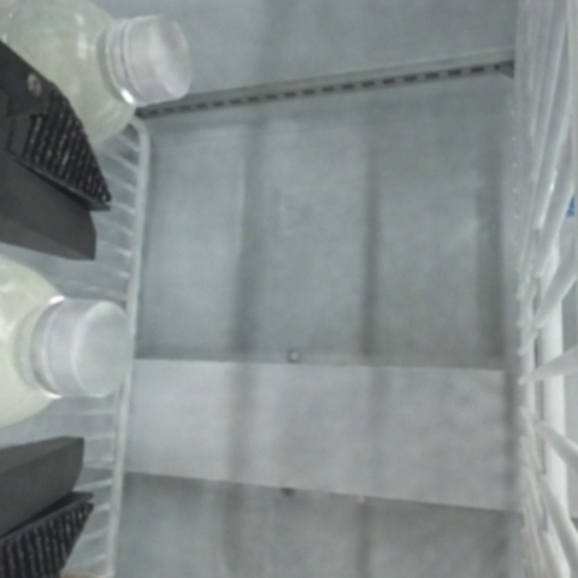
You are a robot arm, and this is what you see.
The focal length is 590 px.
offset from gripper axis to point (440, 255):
Right by 6 inches, up by 3 inches
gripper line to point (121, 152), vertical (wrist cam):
Up by 7 inches
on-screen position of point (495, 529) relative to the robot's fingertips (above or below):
Below
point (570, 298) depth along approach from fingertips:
8 inches
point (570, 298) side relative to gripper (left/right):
Right
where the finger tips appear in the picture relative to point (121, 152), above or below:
Below
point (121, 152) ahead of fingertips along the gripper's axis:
11 inches
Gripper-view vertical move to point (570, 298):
Up
